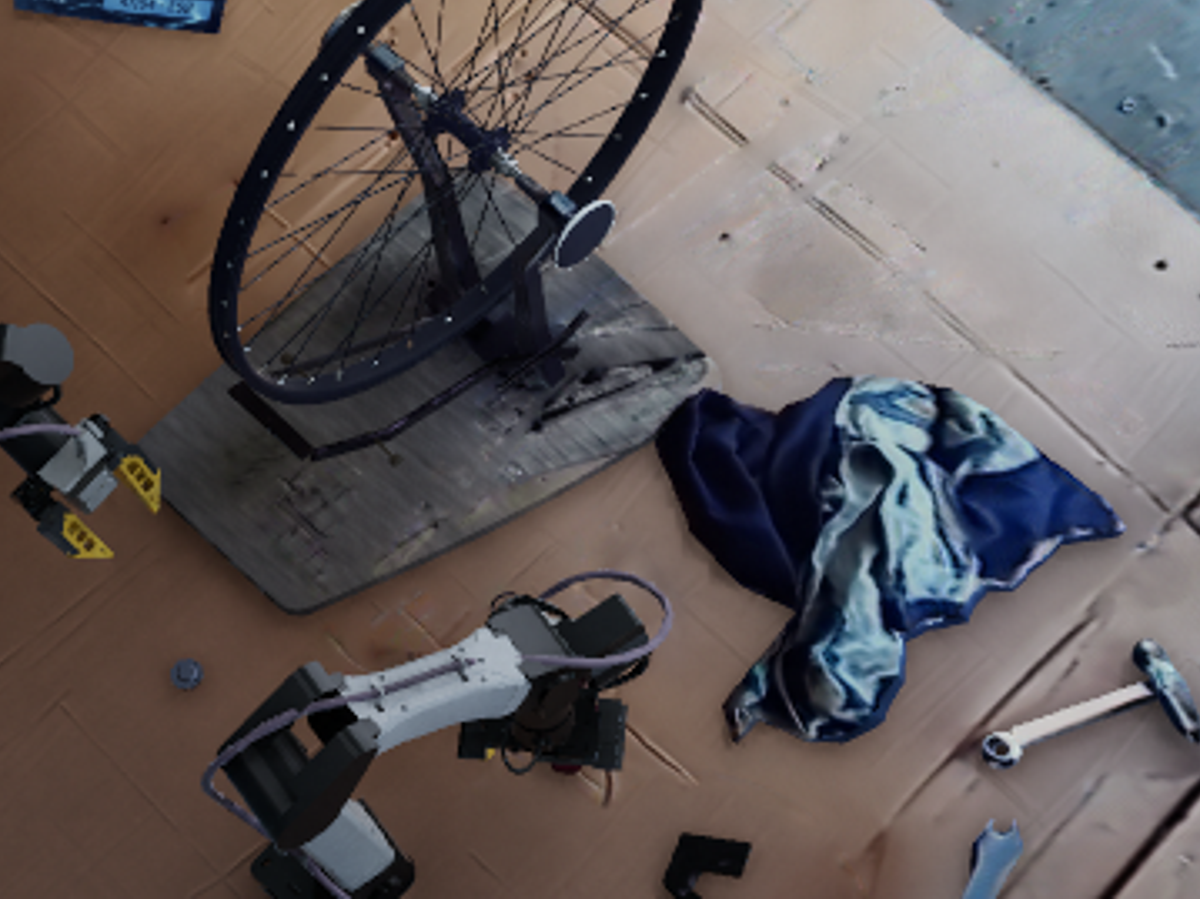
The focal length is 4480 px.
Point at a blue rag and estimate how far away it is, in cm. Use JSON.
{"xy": [897, 519], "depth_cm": 403.3}
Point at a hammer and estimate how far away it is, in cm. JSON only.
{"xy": [1051, 726], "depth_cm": 398.0}
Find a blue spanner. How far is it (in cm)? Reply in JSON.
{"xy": [984, 863], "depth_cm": 393.3}
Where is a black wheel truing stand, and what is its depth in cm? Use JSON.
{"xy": [496, 386], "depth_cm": 407.2}
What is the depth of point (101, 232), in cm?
426.1
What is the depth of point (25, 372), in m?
3.83
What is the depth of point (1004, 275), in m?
4.21
